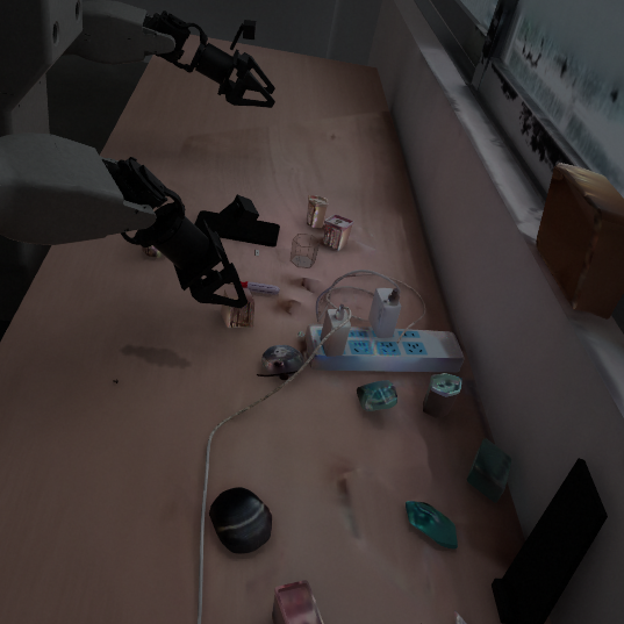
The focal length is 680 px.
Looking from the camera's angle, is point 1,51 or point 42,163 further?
point 1,51

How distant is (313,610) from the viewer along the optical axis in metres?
0.626

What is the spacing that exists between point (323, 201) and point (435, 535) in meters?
0.705

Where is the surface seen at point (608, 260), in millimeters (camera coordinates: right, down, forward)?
(320, -55, 723)

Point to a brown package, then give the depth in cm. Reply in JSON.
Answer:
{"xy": [582, 242], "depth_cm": 82.3}

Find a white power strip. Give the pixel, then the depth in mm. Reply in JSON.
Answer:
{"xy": [381, 357], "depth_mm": 967}

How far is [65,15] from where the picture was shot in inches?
38.40

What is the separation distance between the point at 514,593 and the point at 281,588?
24.8 cm

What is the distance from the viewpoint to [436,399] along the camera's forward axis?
0.898m

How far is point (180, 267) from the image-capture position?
915 millimetres

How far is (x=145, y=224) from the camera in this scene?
835mm

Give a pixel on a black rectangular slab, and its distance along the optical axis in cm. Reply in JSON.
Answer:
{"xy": [567, 535], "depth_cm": 65.0}

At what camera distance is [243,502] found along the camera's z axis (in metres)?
0.742

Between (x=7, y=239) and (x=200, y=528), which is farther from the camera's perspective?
(x=7, y=239)

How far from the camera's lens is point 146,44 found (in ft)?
4.092

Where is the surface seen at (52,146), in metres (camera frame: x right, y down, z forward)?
(-0.281, -0.179, 0.752)

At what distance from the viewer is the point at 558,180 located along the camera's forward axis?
84.9cm

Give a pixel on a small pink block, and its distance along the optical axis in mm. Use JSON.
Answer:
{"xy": [296, 611], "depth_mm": 623}

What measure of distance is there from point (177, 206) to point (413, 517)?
47.5cm

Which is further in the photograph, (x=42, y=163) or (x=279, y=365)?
(x=279, y=365)

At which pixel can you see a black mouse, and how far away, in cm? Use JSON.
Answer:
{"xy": [242, 520], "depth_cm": 72.5}

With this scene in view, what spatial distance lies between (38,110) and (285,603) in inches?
33.93
